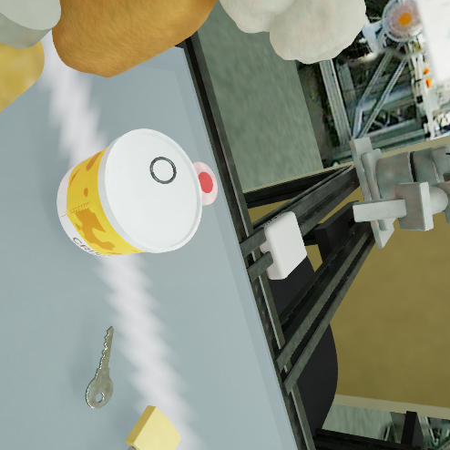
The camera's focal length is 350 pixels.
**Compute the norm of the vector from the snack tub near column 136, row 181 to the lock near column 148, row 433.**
143 mm

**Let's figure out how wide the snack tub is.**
80 mm

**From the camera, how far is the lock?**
197 mm

